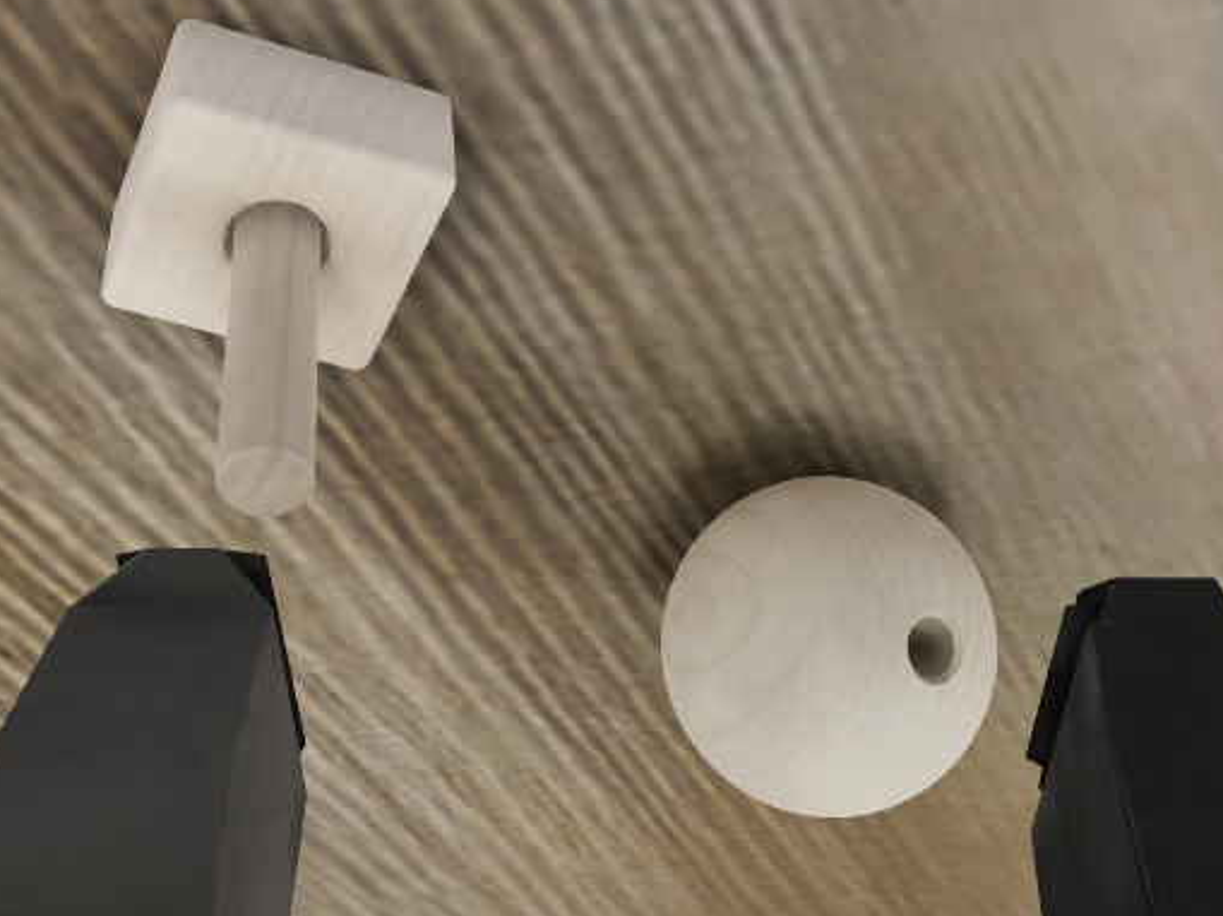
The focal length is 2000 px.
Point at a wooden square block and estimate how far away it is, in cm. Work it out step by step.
Pixel: (383, 217)
Edge pixels: (132, 156), (426, 245)
Size in the image = √((426 − 132)² + (245 − 156)²) = 307 px
Real size ≈ 3.2 cm
Depth = focal length × real size ÷ size in the image = 2000 × 3.2 ÷ 307 = 20.8 cm
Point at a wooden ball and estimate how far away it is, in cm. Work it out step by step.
Pixel: (813, 626)
Edge pixels: (828, 476), (828, 816)
Size in the image = 816 − 476 = 340 px
Real size ≈ 4.0 cm
Depth = focal length × real size ÷ size in the image = 2000 × 4.0 ÷ 340 = 23.5 cm
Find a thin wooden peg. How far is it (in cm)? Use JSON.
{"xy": [263, 465], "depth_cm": 17.8}
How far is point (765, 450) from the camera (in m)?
0.25
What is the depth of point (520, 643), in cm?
27.3
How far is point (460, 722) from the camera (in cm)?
28.3
